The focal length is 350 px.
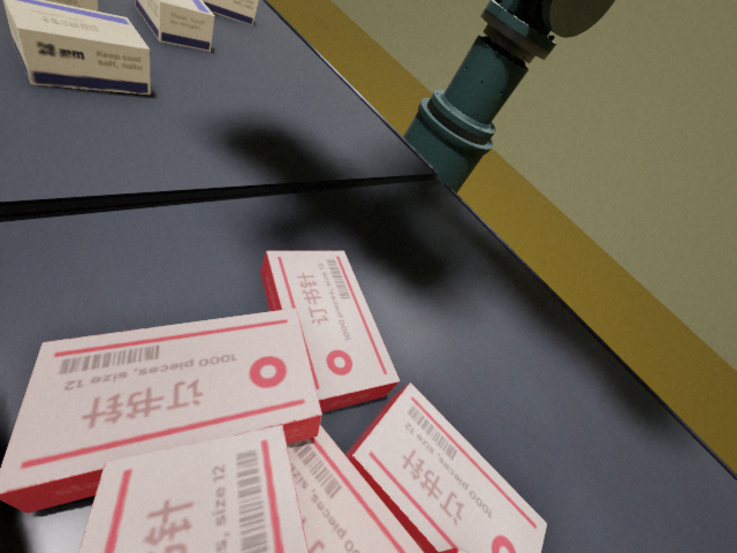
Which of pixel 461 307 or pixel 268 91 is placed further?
pixel 268 91

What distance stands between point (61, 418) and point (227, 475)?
43 millimetres

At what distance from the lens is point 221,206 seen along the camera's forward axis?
6.94 inches

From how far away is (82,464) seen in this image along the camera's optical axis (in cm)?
7.7

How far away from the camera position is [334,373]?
126 millimetres

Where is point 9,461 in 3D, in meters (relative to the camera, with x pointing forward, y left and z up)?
(0.075, 0.077, -0.039)

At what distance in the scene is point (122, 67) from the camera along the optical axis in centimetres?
18.8

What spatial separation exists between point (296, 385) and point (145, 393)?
3.8 centimetres

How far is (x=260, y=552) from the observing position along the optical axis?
0.065 m

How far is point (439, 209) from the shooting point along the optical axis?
0.276 metres

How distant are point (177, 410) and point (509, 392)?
0.506 ft

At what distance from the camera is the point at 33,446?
0.256ft

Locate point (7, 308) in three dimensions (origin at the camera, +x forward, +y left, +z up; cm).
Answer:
(10.9, 11.2, -1.0)

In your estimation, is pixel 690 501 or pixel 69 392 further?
pixel 690 501

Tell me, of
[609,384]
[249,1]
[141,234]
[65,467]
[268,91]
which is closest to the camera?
[65,467]

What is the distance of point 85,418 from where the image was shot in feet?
0.275

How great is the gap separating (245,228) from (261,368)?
93mm
